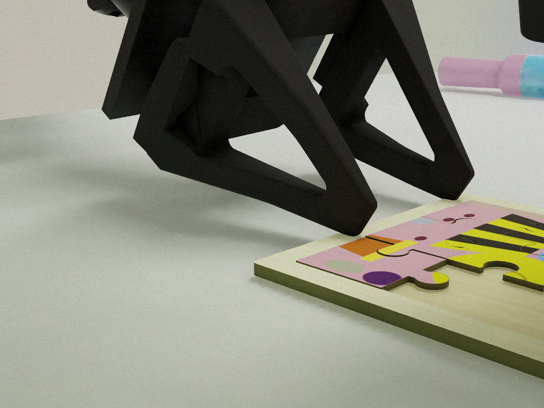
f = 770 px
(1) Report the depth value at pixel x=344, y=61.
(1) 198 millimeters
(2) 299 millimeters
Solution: 2
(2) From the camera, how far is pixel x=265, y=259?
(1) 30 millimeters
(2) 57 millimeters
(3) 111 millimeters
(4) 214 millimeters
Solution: 4
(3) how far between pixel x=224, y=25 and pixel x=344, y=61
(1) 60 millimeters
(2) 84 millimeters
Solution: 2
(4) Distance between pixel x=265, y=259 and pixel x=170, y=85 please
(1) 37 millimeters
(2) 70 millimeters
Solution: 2
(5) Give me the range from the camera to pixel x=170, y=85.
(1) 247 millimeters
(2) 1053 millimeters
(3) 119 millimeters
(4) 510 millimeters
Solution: 1
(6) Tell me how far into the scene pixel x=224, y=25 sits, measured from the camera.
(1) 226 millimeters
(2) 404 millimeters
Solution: 1
